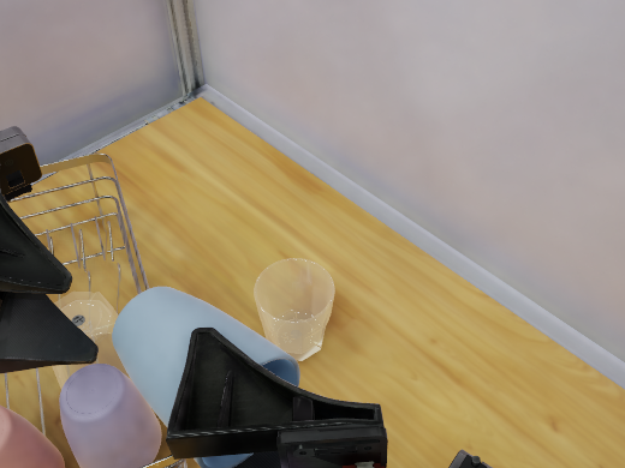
The depth at the surface at (148, 233) is 32.5 in.
The camera is separated from the clear cup at pixel (299, 283) by 27.7 in.
Given the surface at (516, 402) and the surface at (213, 251), the farther one from the lens is the surface at (213, 251).
From where the picture was taken, the silver wire dish rack at pixel (61, 163) is about 29.6 in away.
As the crow flies, the clear cup at pixel (299, 283) to the silver wire dish rack at pixel (61, 163) is 12.6 in.
